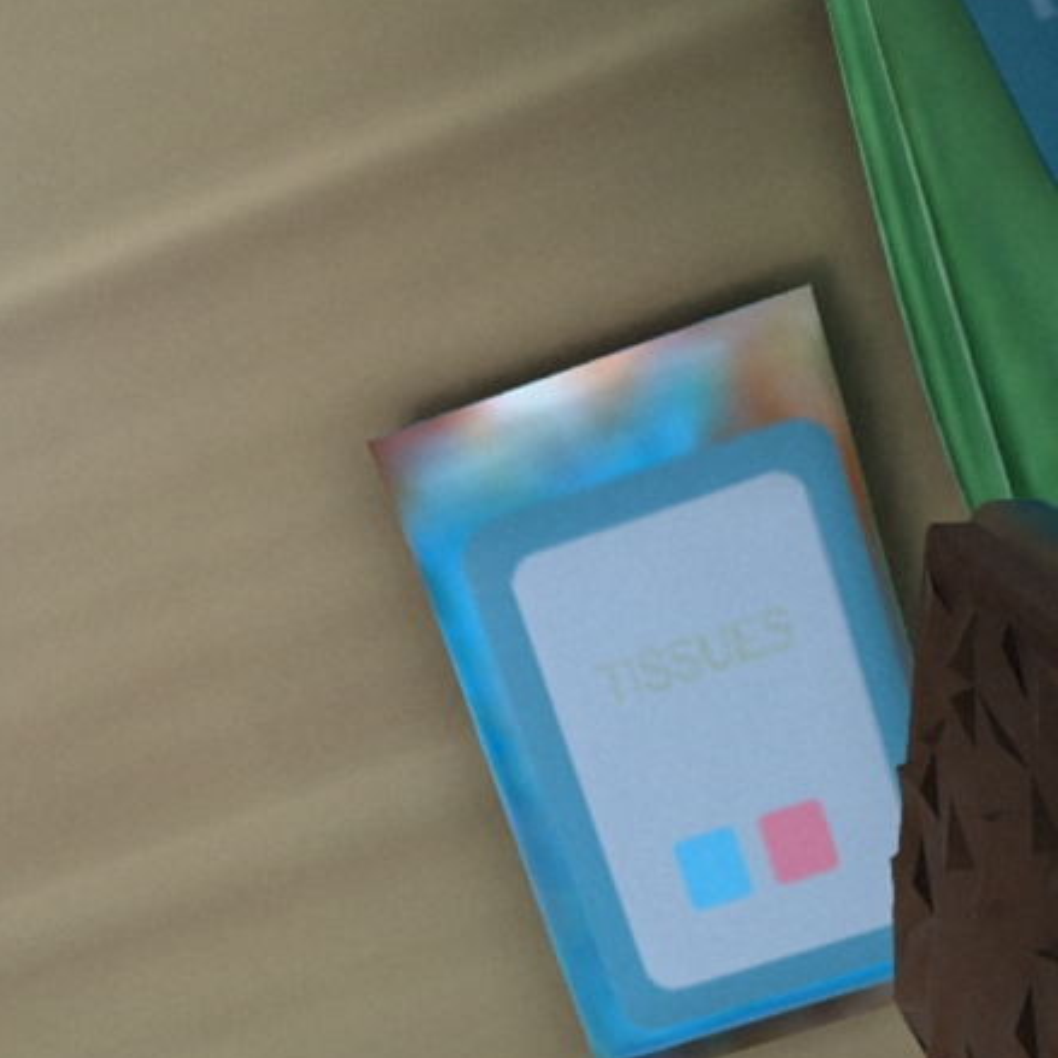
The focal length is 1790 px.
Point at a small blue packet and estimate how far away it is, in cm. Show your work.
Location: (579, 591)
Edge pixels: (492, 770), (903, 625)
Apparent size = √((903 - 492)² + (770 - 625)²) = 436 px
Physical size ≈ 5.3 cm
Depth = focal length × physical size / apparent size = 1790 × 5.3 / 436 = 21.8 cm
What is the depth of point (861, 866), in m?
0.223
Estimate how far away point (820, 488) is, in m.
0.209
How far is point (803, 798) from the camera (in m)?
0.221
